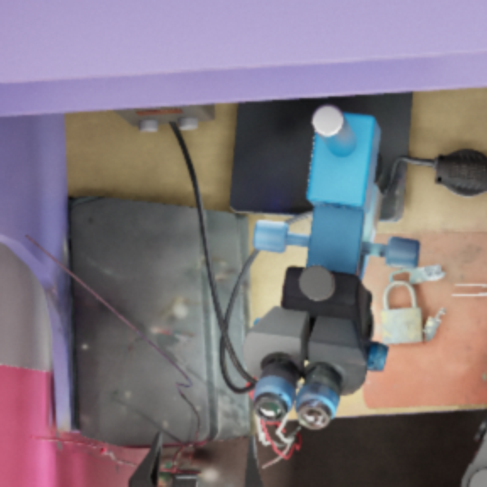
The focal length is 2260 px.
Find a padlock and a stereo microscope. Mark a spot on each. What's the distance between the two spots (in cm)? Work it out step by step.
Padlock: at (396, 332), depth ~ 256.8 cm
Stereo microscope: at (310, 146), depth ~ 259.7 cm
Difference across the image ~ 23.4 cm
Depth difference = 259.7 - 256.8 = 2.9 cm
Distance = sqrt(difference across the image**2 + depth difference**2) = sqrt(23.4**2 + 2.9**2) = 23.6 cm
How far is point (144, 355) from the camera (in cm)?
256.4
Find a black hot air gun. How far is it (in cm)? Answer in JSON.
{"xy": [474, 176], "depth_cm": 256.8}
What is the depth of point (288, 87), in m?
2.180
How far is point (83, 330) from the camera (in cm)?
257.4
